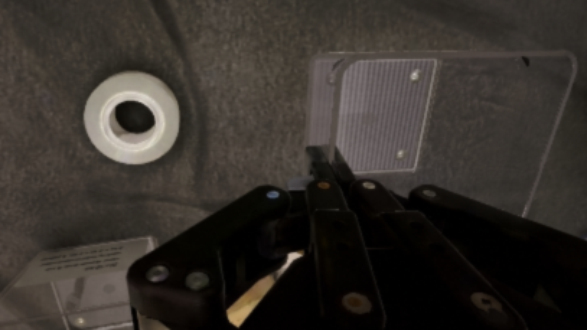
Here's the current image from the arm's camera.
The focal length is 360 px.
Question: Along the viewing direction, how far away is the white tape @ (117, 141)? [cm]
Answer: 20.2 centimetres

Question: What is the depth value of the point at (245, 39)? [cm]
Answer: 21.8 centimetres

Question: Who's closer to the camera, the point at (555, 199) or the point at (238, 261)?
Answer: the point at (238, 261)

